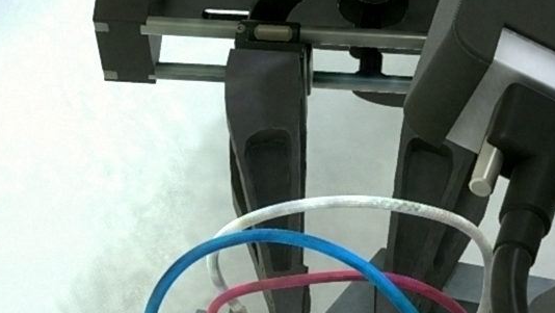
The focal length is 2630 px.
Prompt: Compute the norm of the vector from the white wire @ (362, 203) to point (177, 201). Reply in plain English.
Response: Around 275 mm.

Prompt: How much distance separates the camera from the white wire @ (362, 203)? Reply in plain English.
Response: Looks like 594 mm.

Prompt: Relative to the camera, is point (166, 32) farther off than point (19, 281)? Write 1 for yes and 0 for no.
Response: 0

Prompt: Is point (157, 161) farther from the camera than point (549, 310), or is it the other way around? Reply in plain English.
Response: Probably point (157, 161).

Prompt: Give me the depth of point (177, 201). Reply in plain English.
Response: About 864 mm from the camera.

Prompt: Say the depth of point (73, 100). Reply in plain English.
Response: Close to 905 mm.

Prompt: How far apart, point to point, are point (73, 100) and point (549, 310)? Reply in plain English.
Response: Around 368 mm, point to point.

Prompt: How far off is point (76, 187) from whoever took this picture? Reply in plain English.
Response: It's about 869 mm away.

